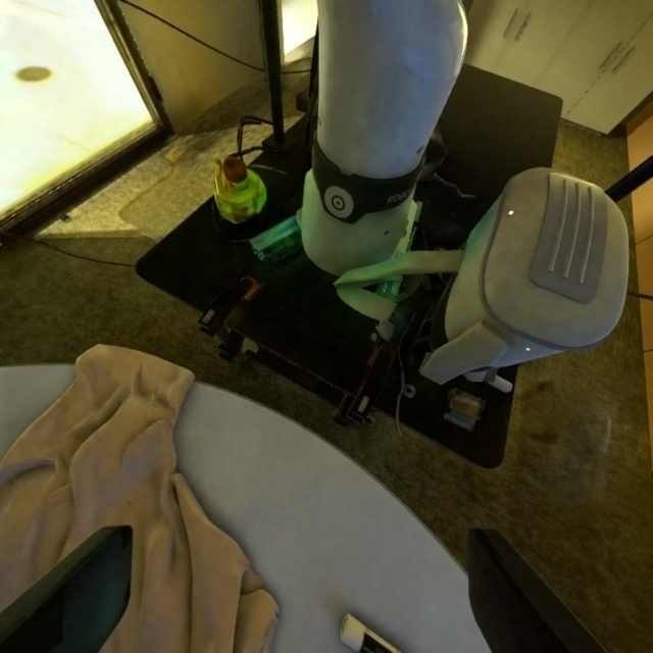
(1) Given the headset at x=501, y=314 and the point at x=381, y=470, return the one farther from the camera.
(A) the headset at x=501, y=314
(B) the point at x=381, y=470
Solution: B
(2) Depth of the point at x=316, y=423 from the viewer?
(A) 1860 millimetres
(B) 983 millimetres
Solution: B
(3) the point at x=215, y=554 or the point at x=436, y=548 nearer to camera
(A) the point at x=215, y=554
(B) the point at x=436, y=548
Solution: A
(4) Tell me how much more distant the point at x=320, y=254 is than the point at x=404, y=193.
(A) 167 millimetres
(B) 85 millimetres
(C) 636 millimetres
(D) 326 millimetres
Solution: B
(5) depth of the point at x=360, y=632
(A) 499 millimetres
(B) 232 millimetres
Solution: B
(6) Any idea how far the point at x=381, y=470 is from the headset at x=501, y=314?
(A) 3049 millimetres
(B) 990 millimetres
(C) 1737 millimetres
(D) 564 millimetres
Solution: B
